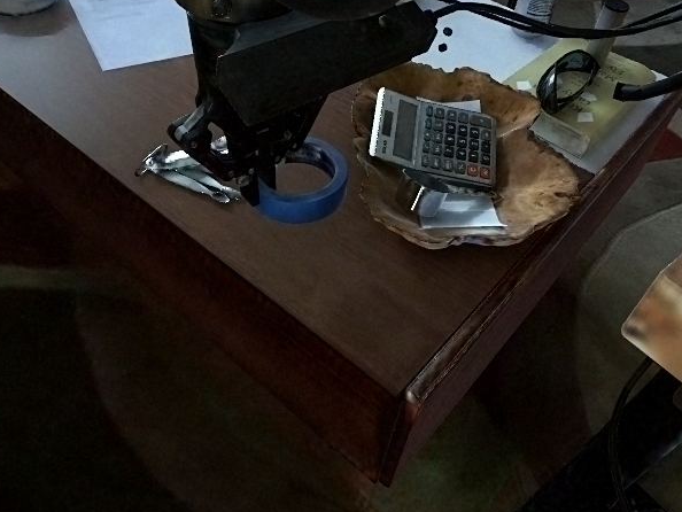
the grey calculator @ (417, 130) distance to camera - 65.7 centimeters
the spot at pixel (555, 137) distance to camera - 72.5 centimeters
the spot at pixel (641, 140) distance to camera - 73.1 centimeters
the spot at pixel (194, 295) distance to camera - 67.5 centimeters
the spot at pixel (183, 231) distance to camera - 59.5 centimeters
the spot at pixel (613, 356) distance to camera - 101.0 centimeters
